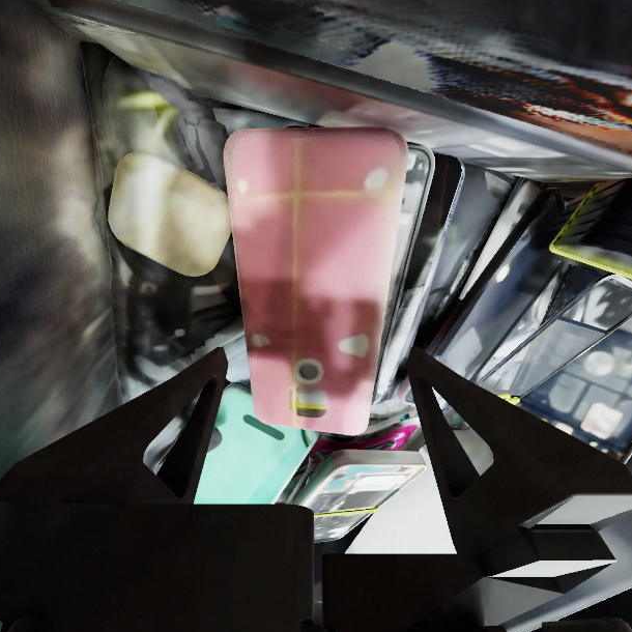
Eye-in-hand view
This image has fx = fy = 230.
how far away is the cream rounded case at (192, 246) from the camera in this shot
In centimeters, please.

around 11.8 cm

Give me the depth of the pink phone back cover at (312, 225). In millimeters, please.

around 107 mm

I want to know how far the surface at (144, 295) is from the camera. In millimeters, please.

around 128 mm

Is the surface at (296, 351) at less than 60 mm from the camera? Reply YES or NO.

NO

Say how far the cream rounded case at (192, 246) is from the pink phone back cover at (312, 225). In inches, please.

around 2.5 in

